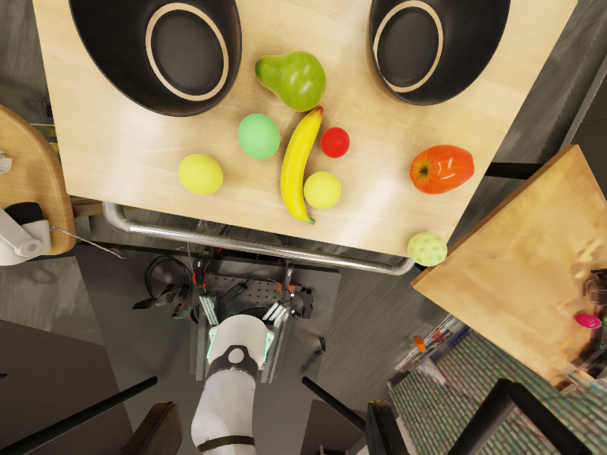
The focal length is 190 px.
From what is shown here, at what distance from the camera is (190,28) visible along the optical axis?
0.810ft

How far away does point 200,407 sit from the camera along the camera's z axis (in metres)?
0.36

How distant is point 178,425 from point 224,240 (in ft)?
1.09

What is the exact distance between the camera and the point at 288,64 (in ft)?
0.73

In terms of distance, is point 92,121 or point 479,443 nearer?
point 92,121

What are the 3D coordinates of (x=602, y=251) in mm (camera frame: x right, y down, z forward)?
(1027, 83, 646)

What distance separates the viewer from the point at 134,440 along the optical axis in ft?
0.21

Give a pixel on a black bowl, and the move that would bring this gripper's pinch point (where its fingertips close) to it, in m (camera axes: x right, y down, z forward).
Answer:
(414,57), offset (0.177, -0.328, 0.190)

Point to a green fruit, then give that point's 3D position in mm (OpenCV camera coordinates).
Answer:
[304,89], at (1, -170, 232)

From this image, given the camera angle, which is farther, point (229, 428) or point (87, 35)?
point (229, 428)

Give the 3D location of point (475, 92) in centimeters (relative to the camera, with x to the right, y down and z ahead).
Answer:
(28.0, -22.1, 30.7)

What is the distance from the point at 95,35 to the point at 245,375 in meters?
0.59

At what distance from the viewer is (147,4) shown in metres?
0.23

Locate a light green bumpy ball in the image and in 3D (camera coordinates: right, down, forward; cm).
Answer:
(427,248), at (22.3, 3.8, 34.0)

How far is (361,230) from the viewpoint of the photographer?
377 mm

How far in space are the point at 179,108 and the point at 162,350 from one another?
0.76m

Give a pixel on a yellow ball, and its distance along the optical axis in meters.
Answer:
(210, 174), 0.268 meters

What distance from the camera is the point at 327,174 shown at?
11.44 inches

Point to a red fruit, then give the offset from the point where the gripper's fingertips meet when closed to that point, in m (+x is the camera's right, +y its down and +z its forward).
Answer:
(427, 176), offset (0.206, -0.155, 0.205)

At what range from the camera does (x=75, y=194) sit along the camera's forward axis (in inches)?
12.17

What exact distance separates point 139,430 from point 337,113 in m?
0.36

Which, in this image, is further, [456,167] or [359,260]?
[359,260]
